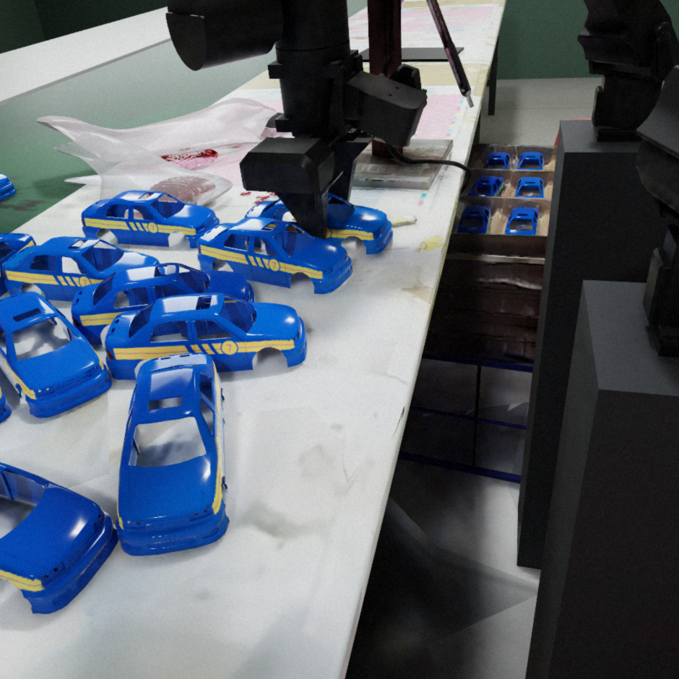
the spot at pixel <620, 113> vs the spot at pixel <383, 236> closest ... spot at pixel <383, 236>
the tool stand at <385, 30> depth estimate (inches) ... 26.8
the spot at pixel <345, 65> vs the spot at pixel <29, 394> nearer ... spot at pixel <29, 394>
